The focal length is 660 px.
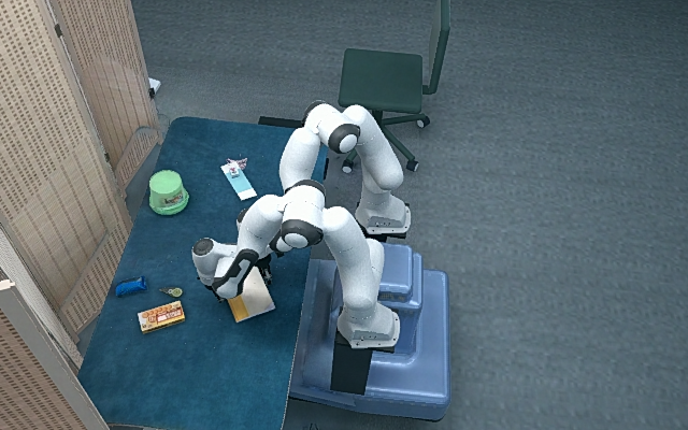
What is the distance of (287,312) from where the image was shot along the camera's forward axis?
238.8 cm

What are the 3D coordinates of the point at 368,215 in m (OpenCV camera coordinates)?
(0.094, 0.002, 2.566)

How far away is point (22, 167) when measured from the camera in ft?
7.580

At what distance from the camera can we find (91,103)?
10.012 ft

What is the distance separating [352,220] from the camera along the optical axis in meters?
1.901

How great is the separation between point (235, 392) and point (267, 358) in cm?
15.7

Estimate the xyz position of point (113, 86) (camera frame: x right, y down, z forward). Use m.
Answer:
(-1.119, -0.623, 3.203)

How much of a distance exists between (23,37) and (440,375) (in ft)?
6.498

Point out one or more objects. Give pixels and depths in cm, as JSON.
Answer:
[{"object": "tasseled blue card", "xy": [248, 191], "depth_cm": 271.3}, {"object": "yellow food box", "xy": [153, 318], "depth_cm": 231.9}, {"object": "green upturned bucket", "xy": [162, 200], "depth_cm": 256.4}, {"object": "office chair", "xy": [395, 88], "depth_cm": 356.0}, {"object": "blue snack packet", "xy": [139, 285], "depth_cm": 238.9}]

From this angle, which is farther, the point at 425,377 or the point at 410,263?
the point at 425,377

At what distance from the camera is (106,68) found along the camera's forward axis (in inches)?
122.26

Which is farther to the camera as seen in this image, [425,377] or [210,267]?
[425,377]

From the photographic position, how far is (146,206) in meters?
2.646

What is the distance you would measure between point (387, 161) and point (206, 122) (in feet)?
3.385

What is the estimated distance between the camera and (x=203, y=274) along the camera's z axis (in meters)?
2.184

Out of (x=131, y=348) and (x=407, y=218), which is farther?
(x=407, y=218)

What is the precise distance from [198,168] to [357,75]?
1.212 m

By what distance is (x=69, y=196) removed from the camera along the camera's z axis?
2577 mm
